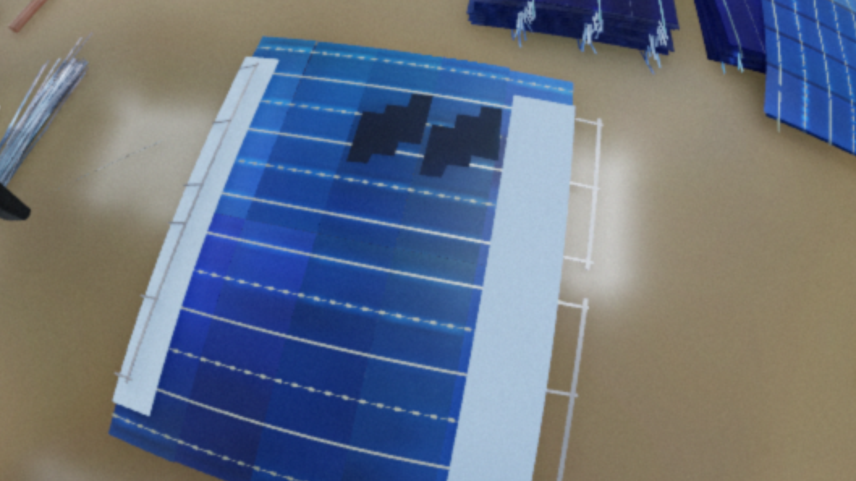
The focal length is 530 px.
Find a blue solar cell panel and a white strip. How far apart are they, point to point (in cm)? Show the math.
Blue solar cell panel: at (376, 339), depth ≈ 20.3 cm
White strip: at (516, 347), depth ≈ 20.1 cm
Gap across the image ≈ 5.4 cm
Depth gap = 20.3 - 20.1 = 0.2 cm
Distance = √(gap across the image² + depth gap²) = √(5.4² + 0.2²) = 5.4 cm
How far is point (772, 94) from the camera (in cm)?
24.9
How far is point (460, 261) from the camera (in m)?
0.22
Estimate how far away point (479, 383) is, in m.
0.20
